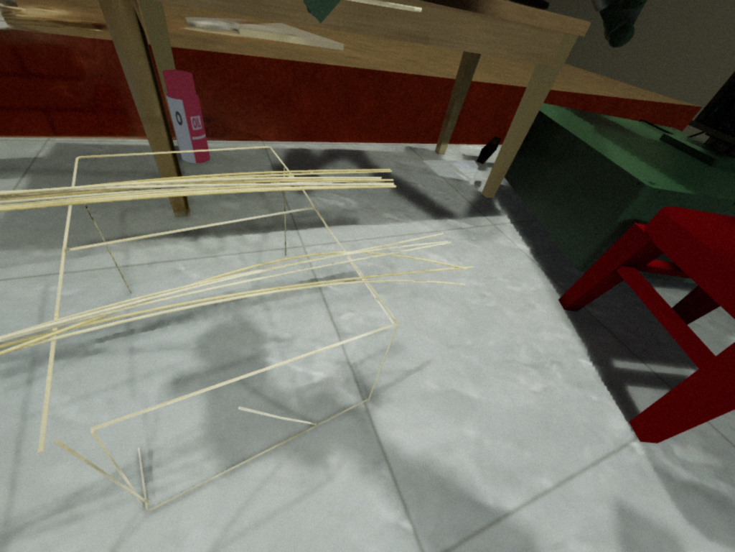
Roughly how far is the low red stool at (687, 403) from the spot at (729, 241) in the actual scene? Use millimeters.
229 millimeters.
Where along the depth axis is the low red stool at (687, 403), counting from the camera? Use millimeters.
402 millimeters.
Determine whether the spot at (637, 200) or the spot at (513, 124) is closer to the camera.
The spot at (637, 200).
The spot at (637, 200) from the spot at (513, 124), distance? Use millimeters.
404 millimeters.
camera to the spot at (654, 251) distance pls
Use millimeters.
500 millimeters.
